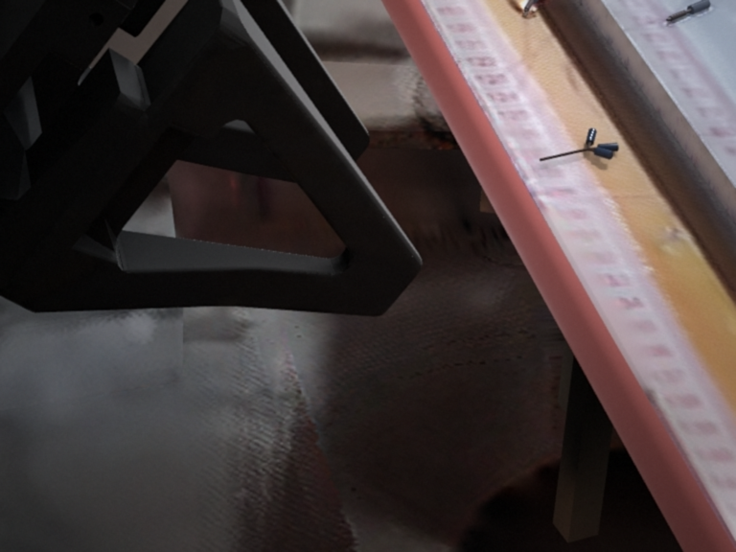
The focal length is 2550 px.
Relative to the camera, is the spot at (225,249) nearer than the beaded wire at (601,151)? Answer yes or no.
yes
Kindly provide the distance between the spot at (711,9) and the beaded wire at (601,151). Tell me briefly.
From the spot at (711,9) to the beaded wire at (601,151) it is 71 millimetres.
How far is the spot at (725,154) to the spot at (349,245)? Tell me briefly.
A string stretched from the spot at (725,154) to the spot at (349,245) would measure 182 millimetres.
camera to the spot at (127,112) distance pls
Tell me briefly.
The distance from the camera to the spot at (127,112) is 442 millimetres.
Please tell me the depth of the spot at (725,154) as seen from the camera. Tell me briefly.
Seen from the camera, the spot at (725,154) lies at a depth of 639 millimetres.
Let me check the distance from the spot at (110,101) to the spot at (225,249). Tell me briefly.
Taking depth into account, the spot at (110,101) and the spot at (225,249) are 50 millimetres apart.
